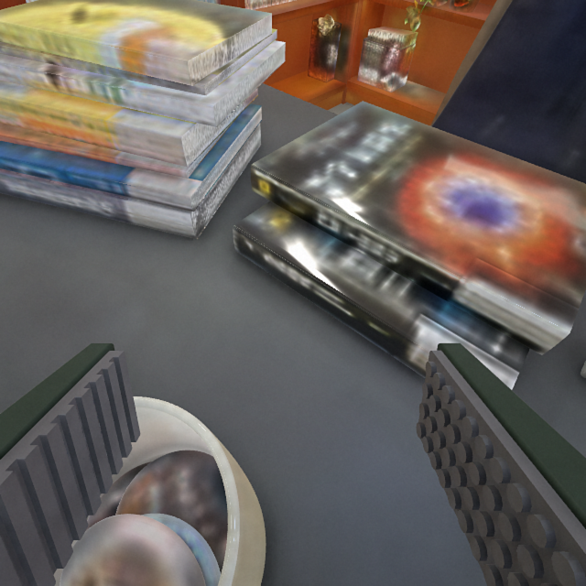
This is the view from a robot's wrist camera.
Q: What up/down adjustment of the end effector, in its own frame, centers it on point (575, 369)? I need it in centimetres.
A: down by 8.2
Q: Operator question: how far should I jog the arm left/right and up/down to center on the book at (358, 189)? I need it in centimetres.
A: right by 5.3; up by 3.1
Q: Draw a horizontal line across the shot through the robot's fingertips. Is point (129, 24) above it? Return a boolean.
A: true
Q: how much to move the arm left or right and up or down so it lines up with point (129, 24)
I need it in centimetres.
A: left by 13.0; up by 15.6
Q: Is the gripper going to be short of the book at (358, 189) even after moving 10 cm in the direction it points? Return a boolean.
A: true
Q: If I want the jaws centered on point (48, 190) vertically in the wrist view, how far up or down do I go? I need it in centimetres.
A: up by 2.7
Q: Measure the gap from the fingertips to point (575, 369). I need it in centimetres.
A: 24.8
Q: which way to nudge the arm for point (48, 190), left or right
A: left
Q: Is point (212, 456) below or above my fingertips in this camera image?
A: below
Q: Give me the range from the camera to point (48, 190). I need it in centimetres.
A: 29.3
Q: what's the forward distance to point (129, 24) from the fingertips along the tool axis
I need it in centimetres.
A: 27.2
